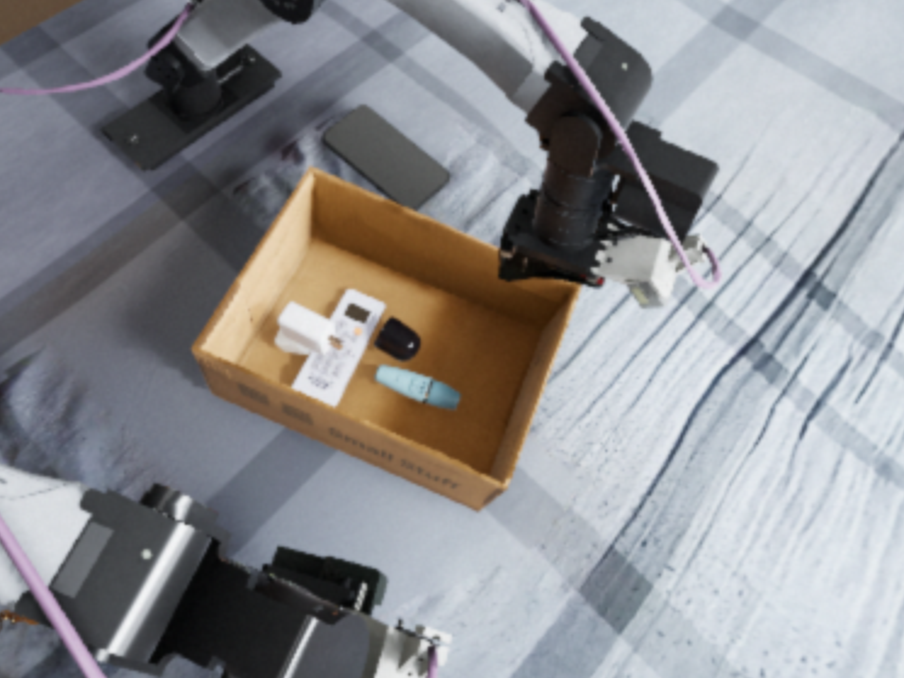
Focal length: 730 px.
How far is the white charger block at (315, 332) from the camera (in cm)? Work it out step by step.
Real size ≈ 6.7 cm
Edges: (279, 314), (342, 346)
Apparent size = √((342 − 279)² + (346 − 314)²) = 71 px
Depth = focal length × real size / apparent size = 730 × 6.7 / 71 = 68.9 cm
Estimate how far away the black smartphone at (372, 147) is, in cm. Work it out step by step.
Real size ≈ 15.2 cm
Edges: (340, 121), (432, 196)
Apparent size = √((432 − 340)² + (196 − 121)²) = 119 px
Depth = focal length × real size / apparent size = 730 × 15.2 / 119 = 93.2 cm
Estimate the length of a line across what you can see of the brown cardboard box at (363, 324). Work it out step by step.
Real size ≈ 31.0 cm
Edges: (241, 270), (539, 402)
Apparent size = √((539 − 241)² + (402 − 270)²) = 326 px
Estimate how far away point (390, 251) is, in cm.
79.6
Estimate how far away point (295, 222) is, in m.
0.763
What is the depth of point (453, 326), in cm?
79.5
